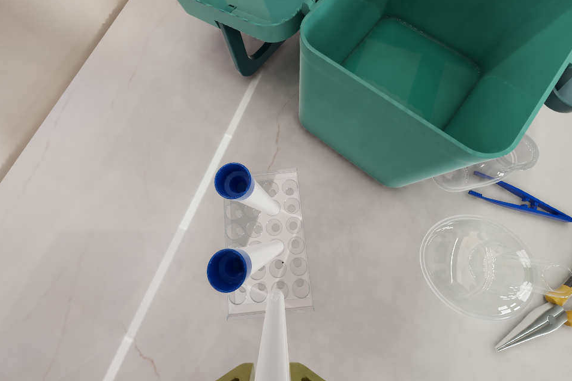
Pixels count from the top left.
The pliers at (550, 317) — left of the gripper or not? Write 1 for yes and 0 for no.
0
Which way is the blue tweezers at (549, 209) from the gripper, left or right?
Right
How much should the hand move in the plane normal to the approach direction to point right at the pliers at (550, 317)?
Right: 25.1 centimetres, then down: 8.7 centimetres
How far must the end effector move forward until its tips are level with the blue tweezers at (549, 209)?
~15.1 centimetres
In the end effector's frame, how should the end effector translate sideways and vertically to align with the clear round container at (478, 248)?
Right: 16.5 centimetres, then down: 1.4 centimetres
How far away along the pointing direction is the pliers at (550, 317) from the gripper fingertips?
~9.6 centimetres
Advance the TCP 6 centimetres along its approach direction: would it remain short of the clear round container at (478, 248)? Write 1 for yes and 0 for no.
1
